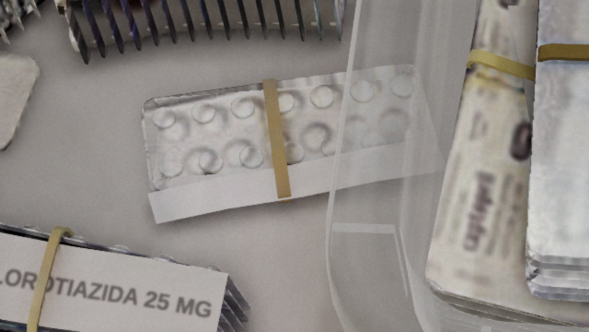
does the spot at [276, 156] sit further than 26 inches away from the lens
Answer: no
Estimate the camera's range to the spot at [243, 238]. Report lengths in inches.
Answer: 19.8
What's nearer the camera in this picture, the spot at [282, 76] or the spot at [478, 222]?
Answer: spot at [478, 222]
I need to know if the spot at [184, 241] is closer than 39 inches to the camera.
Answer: yes
